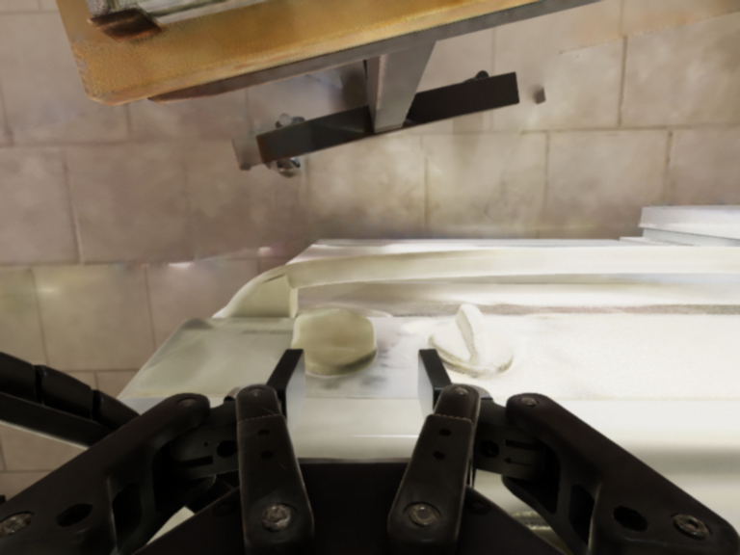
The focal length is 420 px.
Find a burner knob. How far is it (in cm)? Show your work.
Position in the image: (349, 352)
Opposite edges: (292, 342), (375, 342)
Size in the image = 375 - 292 = 83 px
Physical size ≈ 5.3 cm
Depth = focal length * physical size / size in the image = 420 * 5.3 / 83 = 26.8 cm
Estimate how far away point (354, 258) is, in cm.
33.3
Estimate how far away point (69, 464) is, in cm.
9.2
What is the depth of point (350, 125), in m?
0.924
